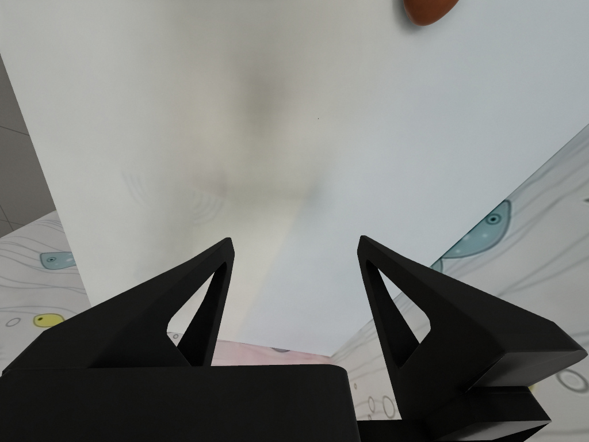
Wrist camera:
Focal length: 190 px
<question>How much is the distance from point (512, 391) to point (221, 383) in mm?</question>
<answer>74</answer>
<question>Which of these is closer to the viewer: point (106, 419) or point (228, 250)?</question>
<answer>point (106, 419)</answer>
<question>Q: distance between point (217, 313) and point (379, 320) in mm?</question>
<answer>80</answer>
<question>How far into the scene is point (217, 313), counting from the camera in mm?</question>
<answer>95</answer>
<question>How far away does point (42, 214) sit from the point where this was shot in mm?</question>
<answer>1090</answer>
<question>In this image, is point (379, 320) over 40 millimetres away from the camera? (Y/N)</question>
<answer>Y</answer>
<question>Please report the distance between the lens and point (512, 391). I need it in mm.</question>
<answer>51</answer>
